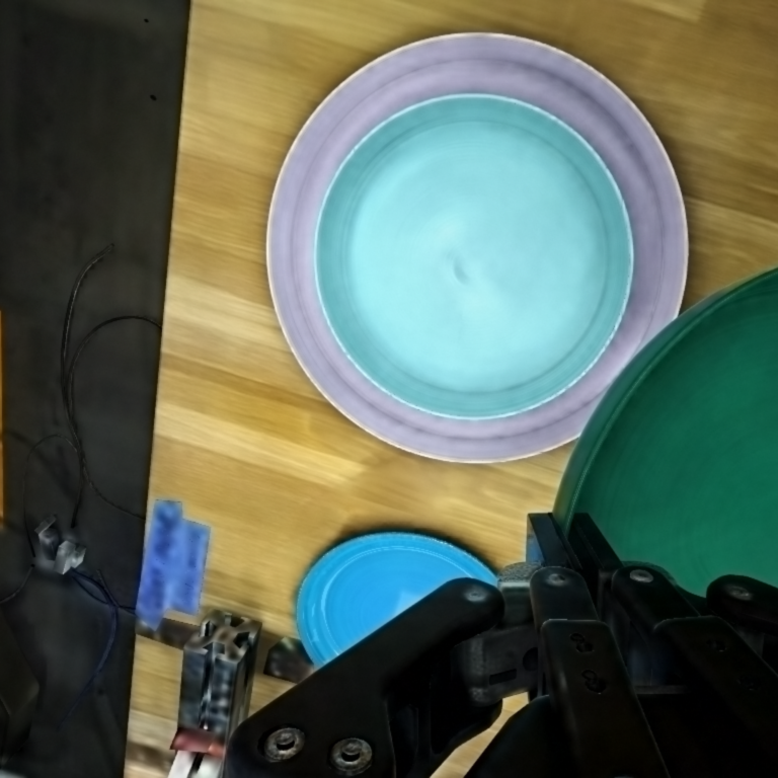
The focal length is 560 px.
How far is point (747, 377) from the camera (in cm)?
18.4
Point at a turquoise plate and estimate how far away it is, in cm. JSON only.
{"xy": [474, 200], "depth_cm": 32.7}
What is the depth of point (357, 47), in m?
0.311
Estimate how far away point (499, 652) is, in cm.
11.2
